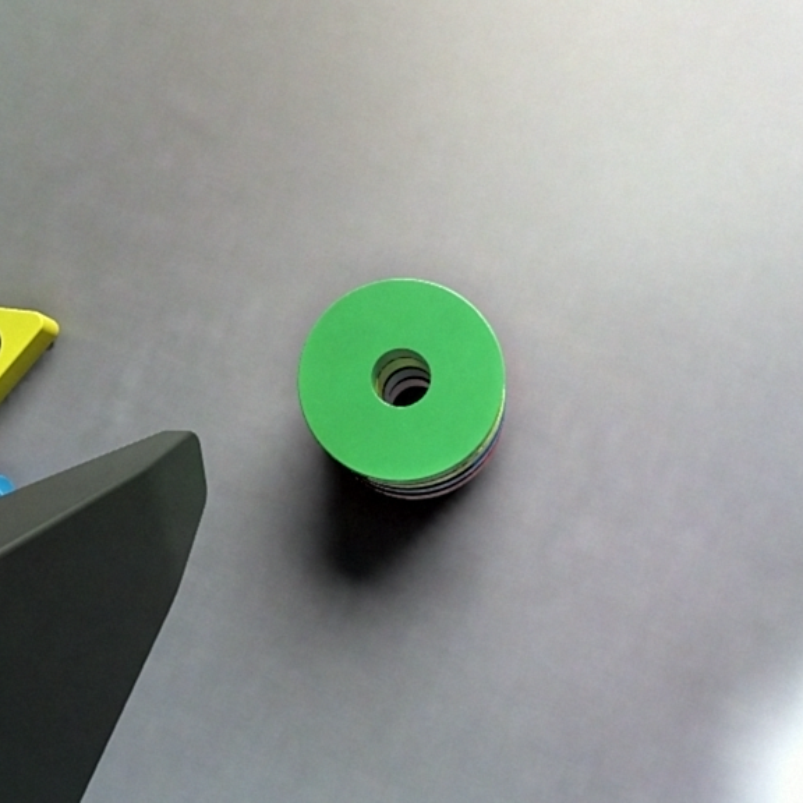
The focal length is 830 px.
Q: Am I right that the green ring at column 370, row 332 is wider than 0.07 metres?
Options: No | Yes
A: No
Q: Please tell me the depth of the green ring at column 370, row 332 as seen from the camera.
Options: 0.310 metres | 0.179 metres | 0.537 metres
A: 0.179 metres
